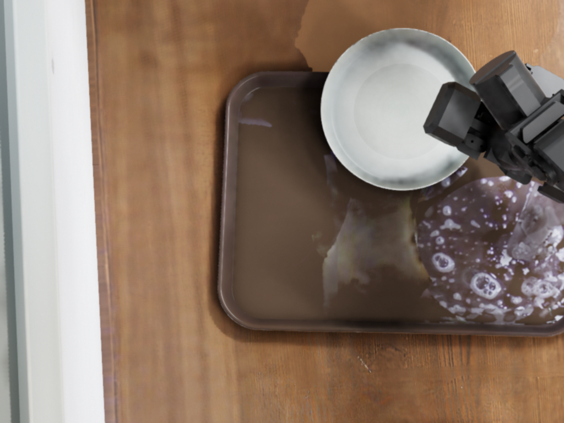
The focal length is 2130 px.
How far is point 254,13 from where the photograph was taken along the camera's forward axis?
8.082 feet

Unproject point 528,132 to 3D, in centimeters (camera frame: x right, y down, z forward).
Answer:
(25.0, -8.0, 215.5)

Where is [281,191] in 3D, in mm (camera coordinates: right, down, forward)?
(0, -23, 2410)

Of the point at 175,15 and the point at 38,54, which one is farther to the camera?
the point at 175,15

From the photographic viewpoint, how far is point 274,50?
2452 millimetres

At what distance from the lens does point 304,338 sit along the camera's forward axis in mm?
2373

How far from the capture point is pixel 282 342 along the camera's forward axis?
2372mm

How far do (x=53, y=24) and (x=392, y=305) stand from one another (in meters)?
0.515

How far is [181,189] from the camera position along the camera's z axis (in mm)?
2417

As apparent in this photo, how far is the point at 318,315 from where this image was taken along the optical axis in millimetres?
2375

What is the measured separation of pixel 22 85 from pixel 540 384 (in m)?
0.683

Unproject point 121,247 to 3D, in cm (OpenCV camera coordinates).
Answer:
(-18.1, 4.1, 240.3)

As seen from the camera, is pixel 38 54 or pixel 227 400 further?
pixel 227 400

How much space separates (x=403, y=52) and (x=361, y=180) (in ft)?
0.508

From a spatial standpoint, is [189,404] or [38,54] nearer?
[38,54]

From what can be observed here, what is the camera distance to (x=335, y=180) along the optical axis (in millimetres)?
2411

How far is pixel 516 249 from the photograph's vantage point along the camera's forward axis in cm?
238.5

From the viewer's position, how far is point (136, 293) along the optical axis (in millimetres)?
2390

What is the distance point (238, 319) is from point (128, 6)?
0.396 m

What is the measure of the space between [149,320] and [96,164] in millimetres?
191

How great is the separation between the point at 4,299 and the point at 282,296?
0.519 metres
